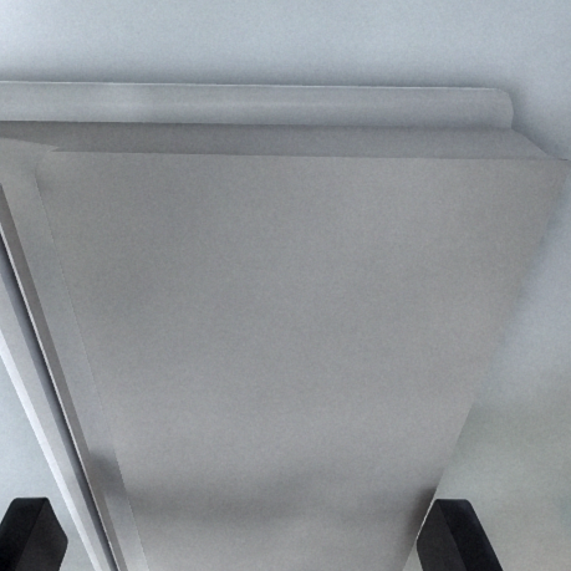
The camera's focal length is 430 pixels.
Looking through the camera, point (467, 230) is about 6.6 centimetres away.
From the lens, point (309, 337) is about 7.5 centimetres away.
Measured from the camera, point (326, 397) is 8.4 centimetres away.
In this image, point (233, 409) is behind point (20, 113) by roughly 2.2 centimetres.
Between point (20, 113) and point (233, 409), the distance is 6.3 centimetres.
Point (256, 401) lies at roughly 8.3 centimetres from the camera.
